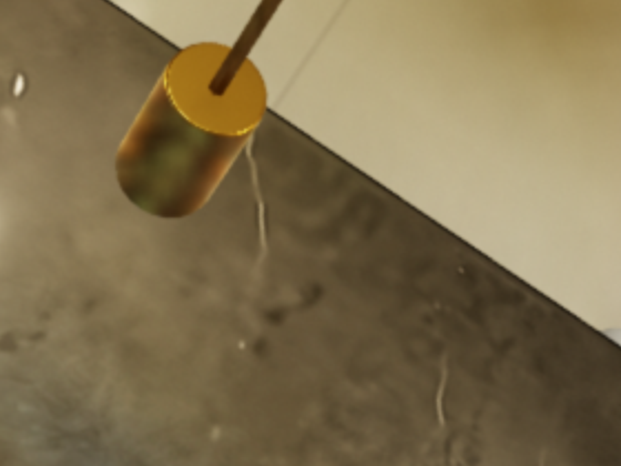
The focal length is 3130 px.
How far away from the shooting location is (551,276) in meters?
3.181

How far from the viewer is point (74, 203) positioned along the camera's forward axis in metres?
2.038

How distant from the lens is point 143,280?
6.657ft

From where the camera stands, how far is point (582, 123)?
129.08 inches

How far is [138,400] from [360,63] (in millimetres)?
1272

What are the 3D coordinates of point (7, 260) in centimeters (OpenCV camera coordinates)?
(-19.3, 1.8, 200.3)

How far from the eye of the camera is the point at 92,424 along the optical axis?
1.972 meters

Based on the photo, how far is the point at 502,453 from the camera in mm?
2060

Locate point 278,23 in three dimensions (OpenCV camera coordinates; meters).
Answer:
(-0.033, -0.214, 3.208)

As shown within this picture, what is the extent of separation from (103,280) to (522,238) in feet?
4.007

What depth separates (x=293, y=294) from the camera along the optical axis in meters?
2.062

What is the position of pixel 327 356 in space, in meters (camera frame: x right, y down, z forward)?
(0.011, 0.081, 2.049)

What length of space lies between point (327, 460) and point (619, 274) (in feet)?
4.062

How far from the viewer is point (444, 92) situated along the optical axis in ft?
10.625

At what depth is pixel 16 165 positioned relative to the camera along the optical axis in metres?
2.036

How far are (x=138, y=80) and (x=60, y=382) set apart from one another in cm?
23.2

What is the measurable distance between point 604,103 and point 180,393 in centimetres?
137.7
